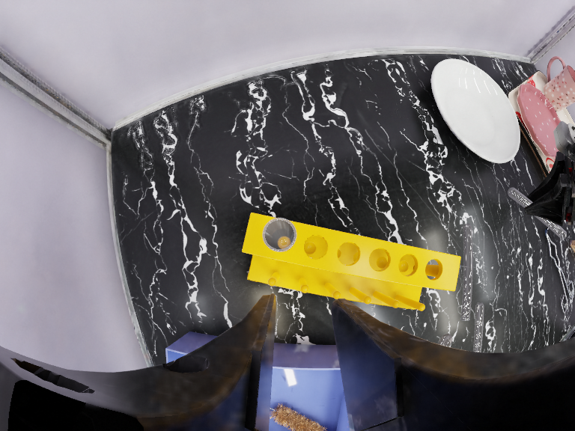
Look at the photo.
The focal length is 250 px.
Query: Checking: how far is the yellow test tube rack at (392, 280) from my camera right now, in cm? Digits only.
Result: 22
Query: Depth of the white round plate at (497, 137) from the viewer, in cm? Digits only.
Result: 32
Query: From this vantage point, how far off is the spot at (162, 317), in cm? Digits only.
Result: 31
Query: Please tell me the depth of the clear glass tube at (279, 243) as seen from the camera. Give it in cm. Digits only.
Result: 31
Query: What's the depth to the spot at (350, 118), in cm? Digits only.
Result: 34
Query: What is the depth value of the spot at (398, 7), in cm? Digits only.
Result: 30
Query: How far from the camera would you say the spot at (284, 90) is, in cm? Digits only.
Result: 35
